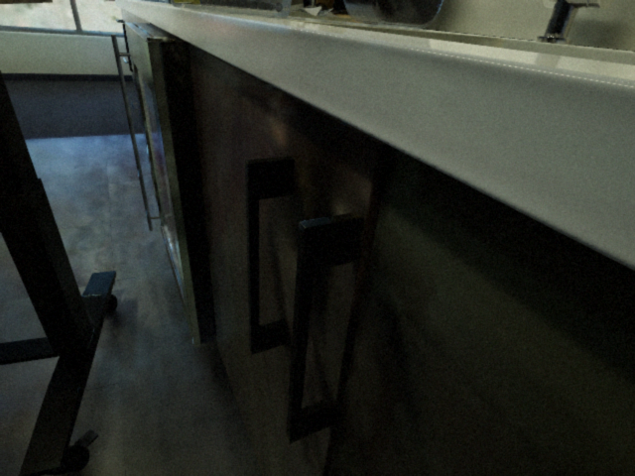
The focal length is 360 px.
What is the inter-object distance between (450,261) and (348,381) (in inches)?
6.47

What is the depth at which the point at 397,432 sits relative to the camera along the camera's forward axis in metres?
0.239

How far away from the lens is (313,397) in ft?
1.177

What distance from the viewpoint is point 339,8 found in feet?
3.318

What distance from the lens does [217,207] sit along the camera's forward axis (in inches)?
24.50

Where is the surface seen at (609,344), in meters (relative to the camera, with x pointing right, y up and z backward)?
(0.093, -0.034, -0.115)

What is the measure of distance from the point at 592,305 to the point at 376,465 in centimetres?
22.1

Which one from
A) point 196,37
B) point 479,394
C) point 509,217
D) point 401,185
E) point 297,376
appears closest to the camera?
point 509,217

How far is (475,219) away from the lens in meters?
0.153

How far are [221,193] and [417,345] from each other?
0.443 metres

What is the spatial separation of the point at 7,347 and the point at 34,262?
316mm

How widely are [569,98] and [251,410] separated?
71.8 cm

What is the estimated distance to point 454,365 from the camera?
0.179 metres

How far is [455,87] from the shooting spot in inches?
4.78

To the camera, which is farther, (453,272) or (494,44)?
(494,44)

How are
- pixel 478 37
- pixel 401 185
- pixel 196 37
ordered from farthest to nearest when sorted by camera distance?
pixel 478 37, pixel 196 37, pixel 401 185

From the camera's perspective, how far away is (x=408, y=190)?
0.614 ft

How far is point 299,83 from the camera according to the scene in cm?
22.3

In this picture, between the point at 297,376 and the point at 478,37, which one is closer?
the point at 297,376

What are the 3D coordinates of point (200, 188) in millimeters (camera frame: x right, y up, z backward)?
(-244, 103, -758)

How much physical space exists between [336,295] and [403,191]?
10.8cm

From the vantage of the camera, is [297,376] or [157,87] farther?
[157,87]

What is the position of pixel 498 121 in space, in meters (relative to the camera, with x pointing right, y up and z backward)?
(0.055, 0.035, -0.110)
